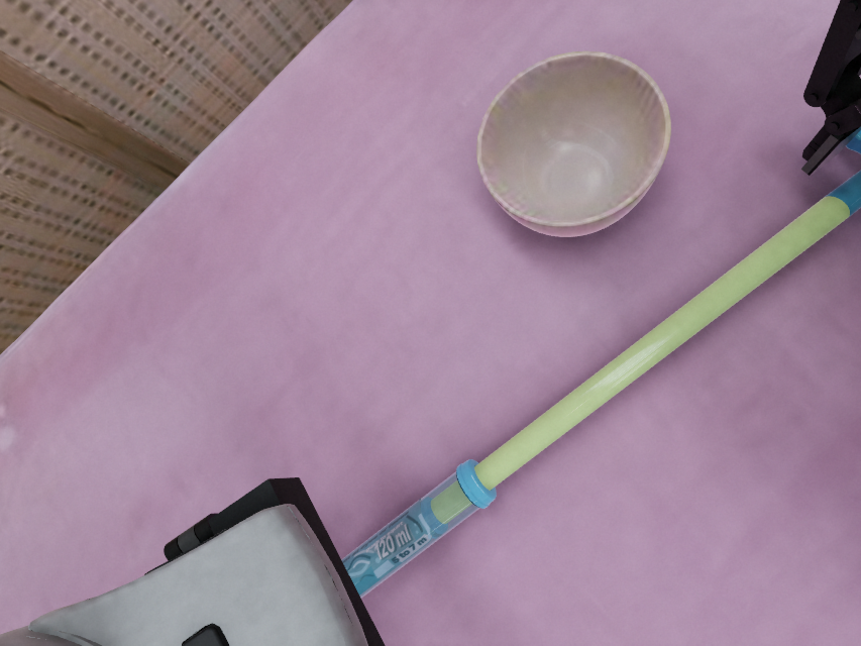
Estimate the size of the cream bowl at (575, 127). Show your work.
Physical size ≈ 12.1 cm
Edges: (504, 210), (644, 70)
Size in the image = √((644 − 504)² + (210 − 70)²) = 198 px
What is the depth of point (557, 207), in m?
0.31
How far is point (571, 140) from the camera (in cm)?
31.3
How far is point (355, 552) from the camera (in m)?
0.28
